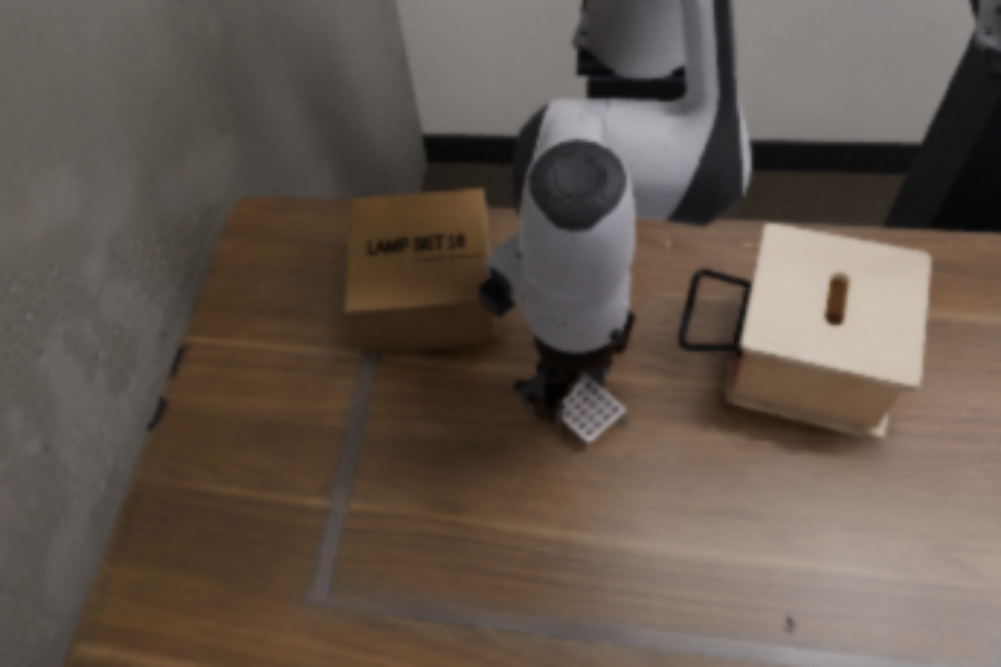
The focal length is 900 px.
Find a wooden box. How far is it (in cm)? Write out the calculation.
Position in the image: (880, 308)
Opposite edges: (812, 422), (857, 240)
Span in the image = √((857 - 812)² + (422 - 240)²) = 187 px
Real span ≈ 18.2 cm
Distance = focal length × real span / span in the image = 900 × 18.2 / 187 = 87.6 cm
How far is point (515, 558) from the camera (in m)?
0.855
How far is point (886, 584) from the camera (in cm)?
79.6
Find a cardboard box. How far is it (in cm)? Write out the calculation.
Position in the image: (427, 276)
Opposite edges: (412, 194), (422, 347)
Span in the image = √((422 - 412)² + (347 - 194)²) = 153 px
Real span ≈ 17.0 cm
Distance = focal length × real span / span in the image = 900 × 17.0 / 153 = 100.0 cm
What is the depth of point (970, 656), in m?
0.755
